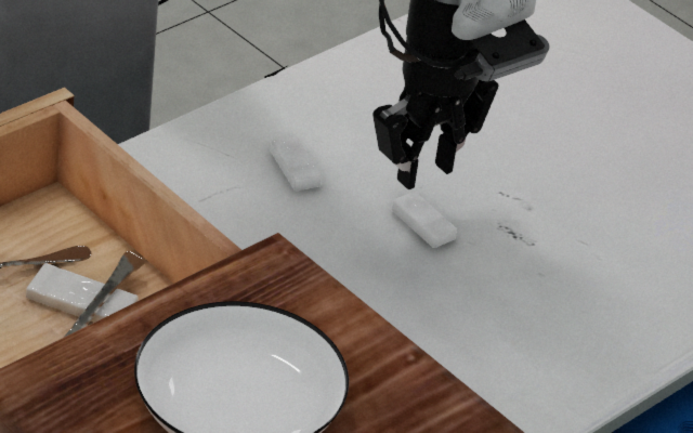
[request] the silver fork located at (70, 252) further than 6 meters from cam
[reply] no
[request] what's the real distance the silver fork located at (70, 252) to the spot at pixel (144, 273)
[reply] Around 0.07 meters, point to point.
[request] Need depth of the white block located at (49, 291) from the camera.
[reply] Roughly 2.24 meters.
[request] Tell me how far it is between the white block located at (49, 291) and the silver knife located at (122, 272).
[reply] Somewhere around 0.07 meters.
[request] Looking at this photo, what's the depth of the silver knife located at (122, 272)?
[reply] About 2.26 meters.
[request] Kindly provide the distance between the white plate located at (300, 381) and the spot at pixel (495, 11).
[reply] Around 0.42 meters.
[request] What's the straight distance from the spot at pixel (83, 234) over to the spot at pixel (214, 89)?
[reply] I'd say 1.15 meters.
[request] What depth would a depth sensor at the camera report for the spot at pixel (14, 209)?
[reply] Close to 2.35 meters.
